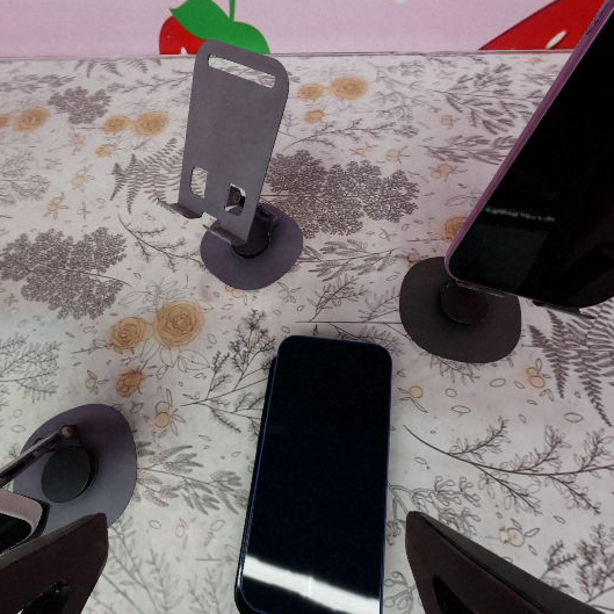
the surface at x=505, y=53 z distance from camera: 12.8 inches.
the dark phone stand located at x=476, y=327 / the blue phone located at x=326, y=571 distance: 7.0 inches.
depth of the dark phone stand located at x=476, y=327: 7.5 inches.
